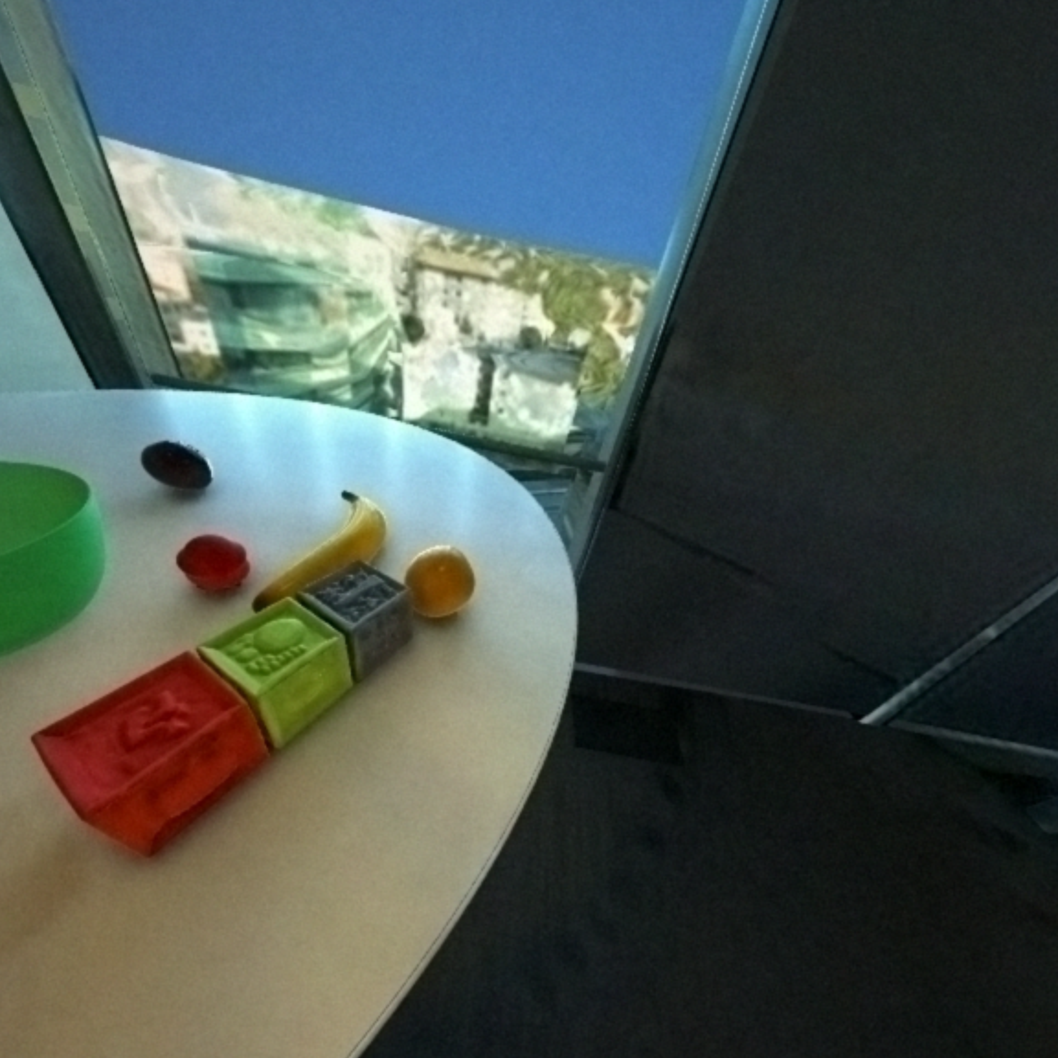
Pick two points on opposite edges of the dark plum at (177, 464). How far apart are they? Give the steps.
Actual size ≈ 4.9 cm
Opposite edges: (177, 441), (177, 488)
Size in the image = 488 - 441 = 47 px
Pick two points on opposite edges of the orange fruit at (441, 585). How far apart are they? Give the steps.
Actual size ≈ 5.6 cm
Opposite edges: (427, 549), (452, 613)
Size in the image = √((452 - 427)² + (613 - 549)²) = 69 px
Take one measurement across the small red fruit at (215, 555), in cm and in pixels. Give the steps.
Actual size ≈ 4.4 cm
Opposite edges: (203, 589), (223, 536)
Size in the image = √((223 - 203)² + (589 - 536)²) = 57 px
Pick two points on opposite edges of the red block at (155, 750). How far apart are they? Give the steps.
Actual size ≈ 7.4 cm
Opposite edges: (115, 690), (200, 817)
Size in the image = √((200 - 115)² + (817 - 690)²) = 153 px
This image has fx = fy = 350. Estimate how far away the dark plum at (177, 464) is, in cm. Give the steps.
Distance from the camera = focal length · actual size / size in the image = 350 · 4.9 / 47 = 36.5 cm
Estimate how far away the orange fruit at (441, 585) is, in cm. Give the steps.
Distance from the camera = focal length · actual size / size in the image = 350 · 5.6 / 69 = 28.4 cm
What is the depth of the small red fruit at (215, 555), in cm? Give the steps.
Distance from the camera = focal length · actual size / size in the image = 350 · 4.4 / 57 = 27.0 cm
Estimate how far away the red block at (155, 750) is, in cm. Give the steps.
Distance from the camera = focal length · actual size / size in the image = 350 · 7.4 / 153 = 16.9 cm
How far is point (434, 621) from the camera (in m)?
0.307
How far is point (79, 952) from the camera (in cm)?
14.1
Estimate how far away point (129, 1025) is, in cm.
13.0
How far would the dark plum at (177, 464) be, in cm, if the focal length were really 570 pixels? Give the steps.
Distance from the camera = focal length · actual size / size in the image = 570 · 4.9 / 47 = 59.4 cm
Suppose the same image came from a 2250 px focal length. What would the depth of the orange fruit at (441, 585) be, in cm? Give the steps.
Distance from the camera = focal length · actual size / size in the image = 2250 · 5.6 / 69 = 182.6 cm
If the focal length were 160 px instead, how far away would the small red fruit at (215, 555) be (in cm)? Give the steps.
Distance from the camera = focal length · actual size / size in the image = 160 · 4.4 / 57 = 12.4 cm
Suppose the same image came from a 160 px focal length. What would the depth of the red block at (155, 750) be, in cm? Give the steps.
Distance from the camera = focal length · actual size / size in the image = 160 · 7.4 / 153 = 7.7 cm
